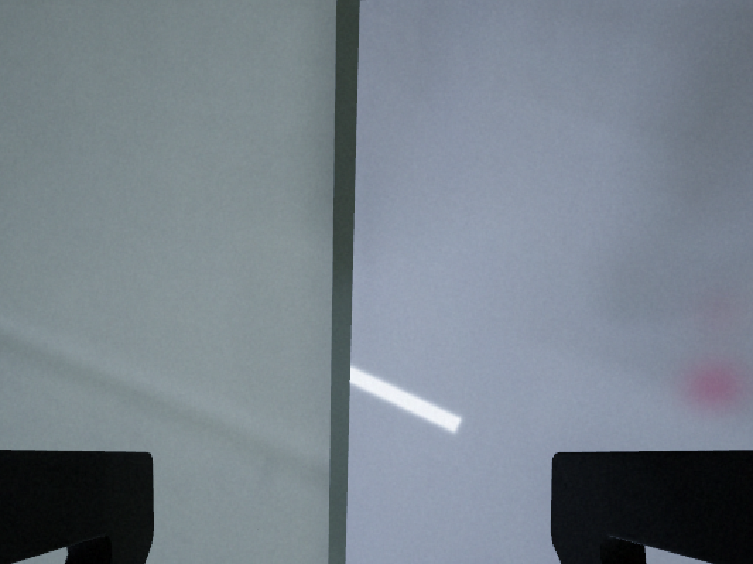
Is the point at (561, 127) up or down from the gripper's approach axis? You'd move up.
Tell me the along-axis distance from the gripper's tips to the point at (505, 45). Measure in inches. 1.0 in along the approach axis.
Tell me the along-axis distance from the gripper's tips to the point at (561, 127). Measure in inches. 1.0 in along the approach axis.
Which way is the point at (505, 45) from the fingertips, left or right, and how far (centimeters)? That's 3.2 cm right.
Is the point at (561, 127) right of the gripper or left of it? I'm going with right.
